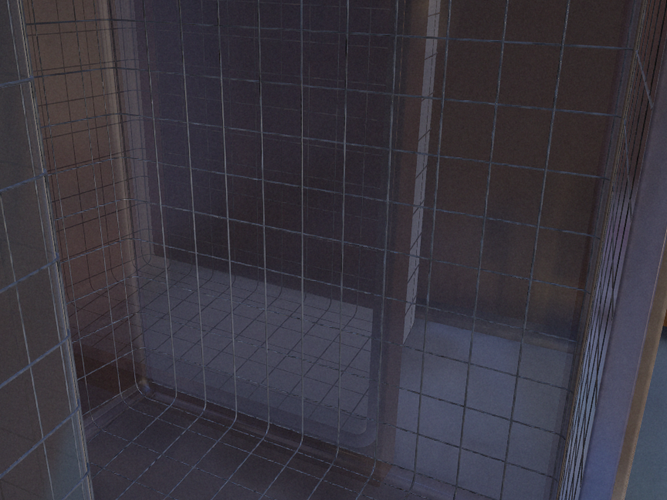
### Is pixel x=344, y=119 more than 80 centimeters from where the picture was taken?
no

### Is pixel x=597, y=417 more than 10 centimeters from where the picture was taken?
yes

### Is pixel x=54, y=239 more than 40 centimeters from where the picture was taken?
no

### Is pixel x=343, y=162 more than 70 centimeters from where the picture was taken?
no

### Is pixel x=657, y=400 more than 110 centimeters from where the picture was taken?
no

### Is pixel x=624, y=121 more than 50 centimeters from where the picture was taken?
no

